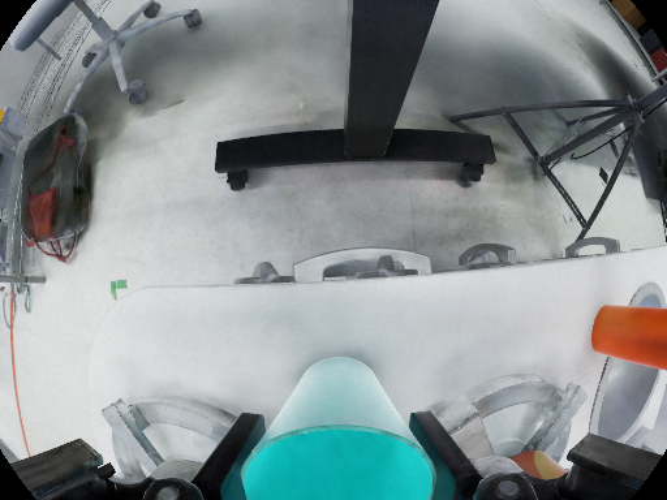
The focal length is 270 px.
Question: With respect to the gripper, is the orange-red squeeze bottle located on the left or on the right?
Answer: right

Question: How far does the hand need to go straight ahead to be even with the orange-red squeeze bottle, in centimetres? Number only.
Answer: 1.2

